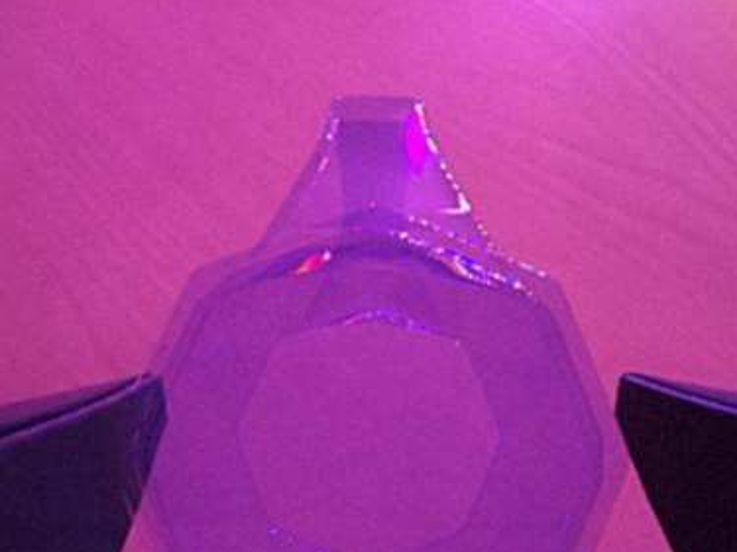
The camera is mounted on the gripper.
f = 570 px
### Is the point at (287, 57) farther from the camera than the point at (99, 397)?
Yes

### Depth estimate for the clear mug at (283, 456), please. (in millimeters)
~63 millimeters

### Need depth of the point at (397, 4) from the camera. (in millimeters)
~214 millimeters

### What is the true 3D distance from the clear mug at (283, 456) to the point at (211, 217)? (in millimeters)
~143 millimeters

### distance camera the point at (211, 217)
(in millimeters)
~192 millimeters

